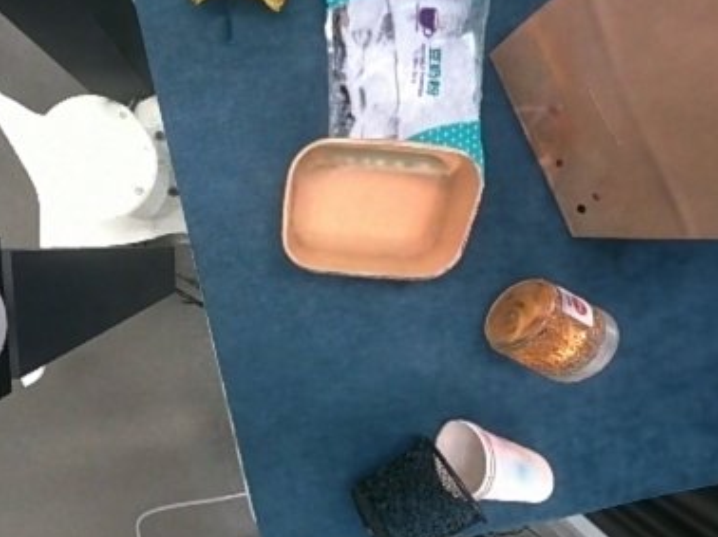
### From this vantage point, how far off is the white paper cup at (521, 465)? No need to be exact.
0.40 metres

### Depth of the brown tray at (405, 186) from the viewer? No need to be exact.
0.37 metres

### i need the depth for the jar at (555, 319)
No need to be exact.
0.37 metres

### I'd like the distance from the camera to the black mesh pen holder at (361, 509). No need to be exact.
0.36 metres

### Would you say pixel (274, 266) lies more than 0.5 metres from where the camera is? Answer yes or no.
No

